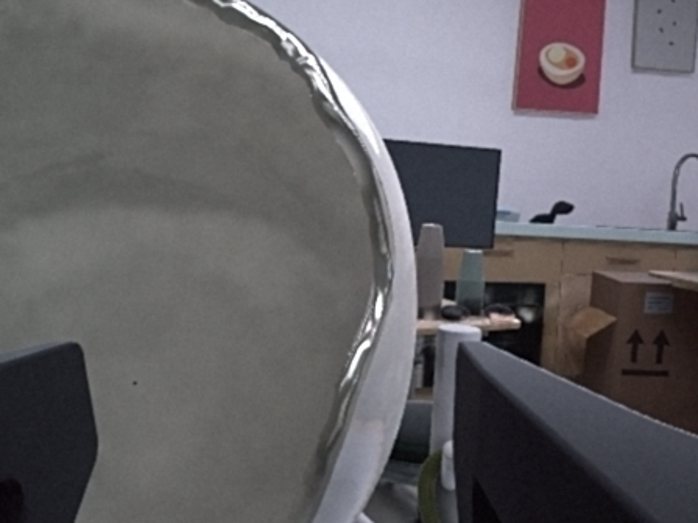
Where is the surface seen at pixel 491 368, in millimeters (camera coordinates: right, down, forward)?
(11, 8, 53)

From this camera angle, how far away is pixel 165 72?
0.159m

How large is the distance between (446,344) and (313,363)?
14.7 centimetres

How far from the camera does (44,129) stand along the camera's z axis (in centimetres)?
17.1

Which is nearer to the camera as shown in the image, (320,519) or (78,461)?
(78,461)

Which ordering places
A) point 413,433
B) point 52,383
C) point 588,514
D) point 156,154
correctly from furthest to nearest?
point 413,433 > point 156,154 > point 52,383 > point 588,514

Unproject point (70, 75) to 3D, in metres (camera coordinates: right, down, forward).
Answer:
(-0.066, -0.045, 0.161)

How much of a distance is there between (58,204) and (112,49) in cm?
4.9

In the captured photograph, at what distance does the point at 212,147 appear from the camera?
17.5 cm

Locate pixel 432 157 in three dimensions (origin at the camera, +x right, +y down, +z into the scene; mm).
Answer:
(250, -311, 1975)

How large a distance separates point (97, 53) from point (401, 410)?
10.9 centimetres

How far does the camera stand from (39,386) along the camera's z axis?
63 mm

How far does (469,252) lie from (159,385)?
1.661 metres

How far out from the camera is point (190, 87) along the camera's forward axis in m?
0.162

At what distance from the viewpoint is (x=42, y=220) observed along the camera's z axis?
181mm

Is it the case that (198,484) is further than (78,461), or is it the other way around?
(198,484)

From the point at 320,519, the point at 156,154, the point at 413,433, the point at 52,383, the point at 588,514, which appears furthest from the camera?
the point at 413,433

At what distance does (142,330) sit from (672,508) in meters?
0.167

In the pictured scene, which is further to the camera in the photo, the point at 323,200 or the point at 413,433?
the point at 413,433

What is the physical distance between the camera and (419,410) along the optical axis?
4.413ft

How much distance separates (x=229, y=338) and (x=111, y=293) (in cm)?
3.5

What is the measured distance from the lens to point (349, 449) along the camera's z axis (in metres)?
0.091

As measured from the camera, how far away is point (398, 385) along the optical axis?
10.4 centimetres
